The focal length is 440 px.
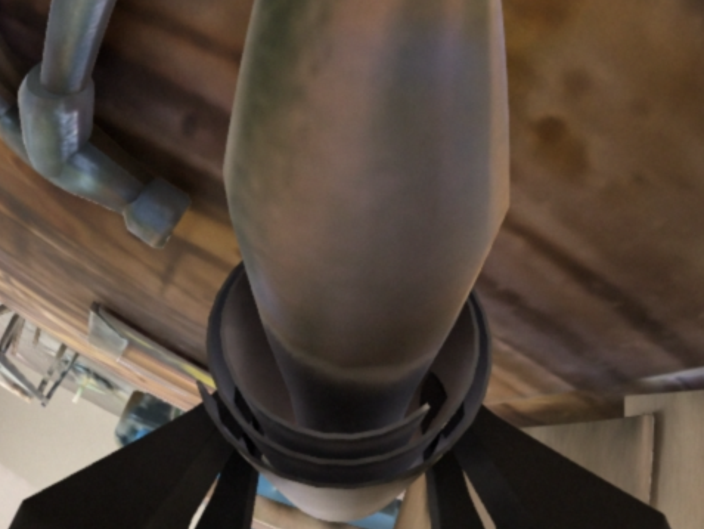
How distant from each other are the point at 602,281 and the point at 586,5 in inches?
3.97

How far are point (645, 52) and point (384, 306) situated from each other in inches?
3.57

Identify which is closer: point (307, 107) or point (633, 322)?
point (307, 107)

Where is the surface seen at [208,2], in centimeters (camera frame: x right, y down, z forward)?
(-3.9, -7.2, 10.2)

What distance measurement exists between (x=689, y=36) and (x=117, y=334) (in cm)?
40.2

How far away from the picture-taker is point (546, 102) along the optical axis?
0.10 meters

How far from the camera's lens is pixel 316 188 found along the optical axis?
42 mm

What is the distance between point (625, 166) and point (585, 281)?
5.4 cm

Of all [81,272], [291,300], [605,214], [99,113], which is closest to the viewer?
[291,300]

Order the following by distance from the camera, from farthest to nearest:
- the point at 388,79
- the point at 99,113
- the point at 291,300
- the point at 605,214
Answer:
the point at 99,113 → the point at 605,214 → the point at 291,300 → the point at 388,79

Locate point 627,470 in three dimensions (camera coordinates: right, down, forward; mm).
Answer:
(130, 95, 162)

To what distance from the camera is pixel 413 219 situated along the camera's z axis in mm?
43

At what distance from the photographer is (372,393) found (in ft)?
0.25

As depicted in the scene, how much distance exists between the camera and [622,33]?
79 millimetres

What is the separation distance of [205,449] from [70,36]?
0.11m

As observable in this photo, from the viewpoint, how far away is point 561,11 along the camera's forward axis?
0.265 feet

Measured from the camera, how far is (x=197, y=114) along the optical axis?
136mm

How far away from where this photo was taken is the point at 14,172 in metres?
0.20

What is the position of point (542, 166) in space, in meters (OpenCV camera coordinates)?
(0.055, -0.028, 0.116)

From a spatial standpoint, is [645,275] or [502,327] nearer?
[645,275]

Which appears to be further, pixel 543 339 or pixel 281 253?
pixel 543 339

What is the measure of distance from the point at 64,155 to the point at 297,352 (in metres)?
0.13

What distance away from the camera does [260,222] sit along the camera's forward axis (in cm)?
4.8
